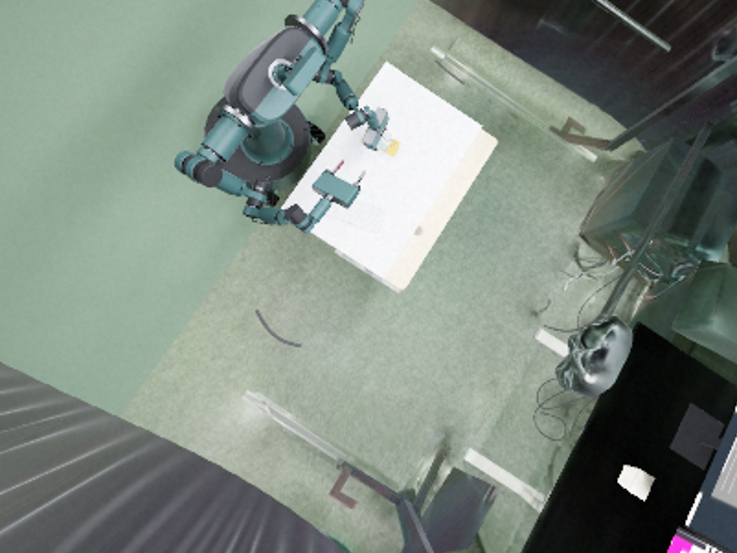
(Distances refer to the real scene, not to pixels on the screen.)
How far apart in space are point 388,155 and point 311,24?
67.5 centimetres

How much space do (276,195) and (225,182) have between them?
36.54 inches

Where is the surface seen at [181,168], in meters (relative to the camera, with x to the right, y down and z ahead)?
(-0.590, -0.345, 1.862)

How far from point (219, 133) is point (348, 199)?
0.462 metres

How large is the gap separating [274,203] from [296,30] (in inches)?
48.60

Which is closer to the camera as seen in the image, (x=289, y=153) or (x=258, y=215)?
(x=258, y=215)

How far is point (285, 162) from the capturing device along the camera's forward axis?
2.781 meters

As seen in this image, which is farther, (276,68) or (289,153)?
(289,153)

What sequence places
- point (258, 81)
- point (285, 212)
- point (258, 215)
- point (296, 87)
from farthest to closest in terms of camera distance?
point (258, 215) > point (285, 212) > point (258, 81) > point (296, 87)

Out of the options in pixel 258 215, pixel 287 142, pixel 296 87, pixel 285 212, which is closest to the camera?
pixel 296 87

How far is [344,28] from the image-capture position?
1.999 meters

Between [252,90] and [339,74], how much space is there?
526mm

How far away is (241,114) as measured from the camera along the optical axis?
1833 millimetres

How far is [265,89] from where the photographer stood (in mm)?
1793

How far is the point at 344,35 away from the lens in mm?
2008

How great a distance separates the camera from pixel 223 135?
1.822 metres

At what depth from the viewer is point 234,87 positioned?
181.4 cm

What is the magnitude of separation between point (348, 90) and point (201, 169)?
64.2 cm

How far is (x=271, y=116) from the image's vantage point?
1.818m

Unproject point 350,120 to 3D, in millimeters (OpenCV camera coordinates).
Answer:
(-67, -557, 2017)

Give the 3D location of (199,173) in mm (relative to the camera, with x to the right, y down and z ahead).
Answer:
(-515, -317, 1797)

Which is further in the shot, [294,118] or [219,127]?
[294,118]

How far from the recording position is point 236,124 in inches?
72.03
